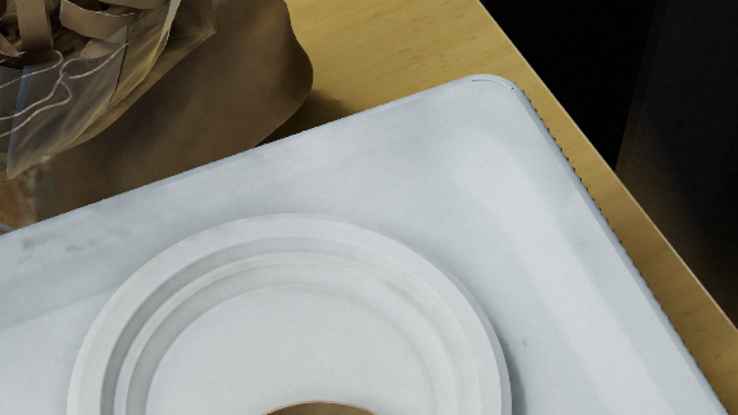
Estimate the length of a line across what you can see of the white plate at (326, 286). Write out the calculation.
True size: about 17.1 cm
Edge pixels: (67, 412), (511, 412)
Apparent size = 511 - 67 = 444 px
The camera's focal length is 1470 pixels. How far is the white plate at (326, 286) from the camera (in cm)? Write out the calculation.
Depth = focal length * true size / apparent size = 1470 * 17.1 / 444 = 56.6 cm
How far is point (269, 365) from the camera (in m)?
0.598
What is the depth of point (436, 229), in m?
0.640
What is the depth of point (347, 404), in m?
0.576
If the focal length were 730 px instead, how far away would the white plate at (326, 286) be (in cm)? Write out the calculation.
Depth = focal length * true size / apparent size = 730 * 17.1 / 444 = 28.1 cm
